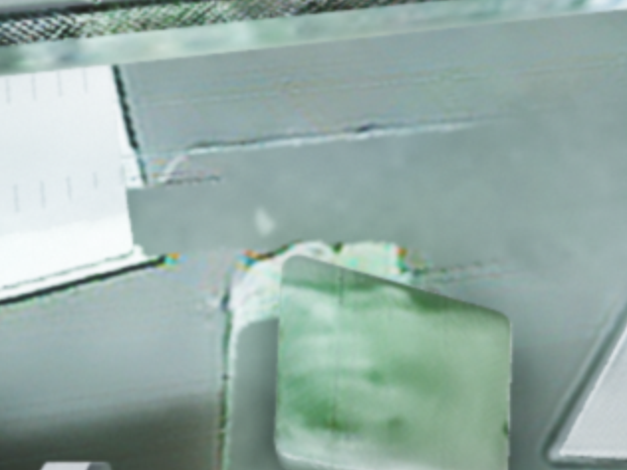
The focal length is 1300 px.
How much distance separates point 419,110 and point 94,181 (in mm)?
64

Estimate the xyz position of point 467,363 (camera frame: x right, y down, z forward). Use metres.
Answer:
(0.026, 0.022, 0.219)

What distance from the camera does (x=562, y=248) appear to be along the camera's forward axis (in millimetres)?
241

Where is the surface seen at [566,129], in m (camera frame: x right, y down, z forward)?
(0.049, -0.021, 0.253)

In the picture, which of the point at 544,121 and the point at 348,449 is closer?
the point at 348,449

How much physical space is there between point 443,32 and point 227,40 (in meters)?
0.13

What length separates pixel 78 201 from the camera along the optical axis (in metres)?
0.25

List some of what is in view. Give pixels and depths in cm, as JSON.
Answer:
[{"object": "green block", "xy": [399, 397], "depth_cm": 21.6}]

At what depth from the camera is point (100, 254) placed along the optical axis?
242 mm

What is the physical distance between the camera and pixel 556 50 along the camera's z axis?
0.26 meters

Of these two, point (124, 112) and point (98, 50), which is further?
point (124, 112)

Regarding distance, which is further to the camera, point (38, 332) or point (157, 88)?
point (157, 88)

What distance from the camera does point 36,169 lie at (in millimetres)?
250

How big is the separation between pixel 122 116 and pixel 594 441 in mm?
110

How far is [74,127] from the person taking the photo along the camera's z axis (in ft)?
0.83

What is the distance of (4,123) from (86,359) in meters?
0.05

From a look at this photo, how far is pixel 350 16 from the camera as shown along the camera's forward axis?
0.14 metres

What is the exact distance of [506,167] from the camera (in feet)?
0.82
